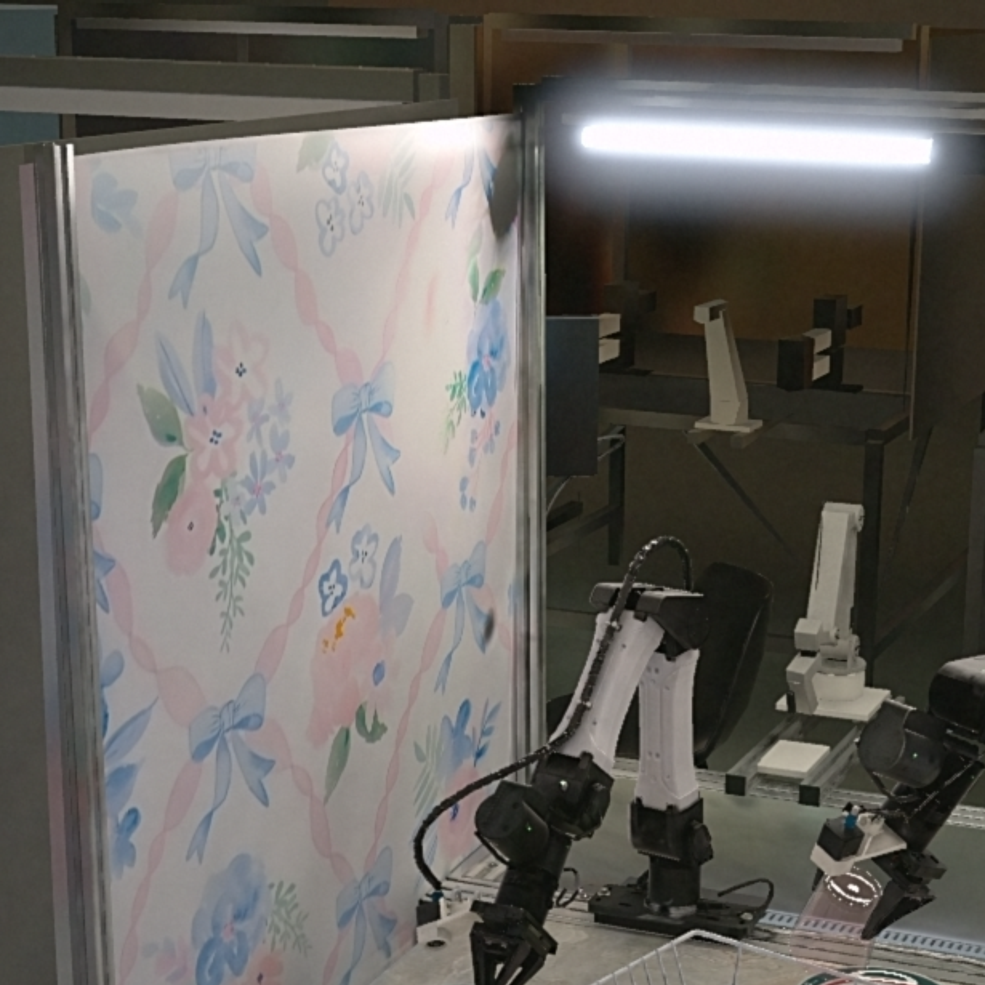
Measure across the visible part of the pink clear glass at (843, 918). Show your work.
True span: about 11.6 cm
Endpoints: (815, 976), (867, 871)
Span in the image = sqrt((867 - 815)^2 + (976 - 871)^2) = 117 px
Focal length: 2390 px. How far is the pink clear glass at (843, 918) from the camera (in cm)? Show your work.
Depth = focal length * true span / span in the image = 2390 * 11.6 / 117 = 237.0 cm
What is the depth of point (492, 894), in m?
2.948
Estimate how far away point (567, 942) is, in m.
2.805
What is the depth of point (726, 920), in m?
2.815
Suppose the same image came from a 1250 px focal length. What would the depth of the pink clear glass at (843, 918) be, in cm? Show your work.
Depth = focal length * true span / span in the image = 1250 * 11.6 / 117 = 123.9 cm
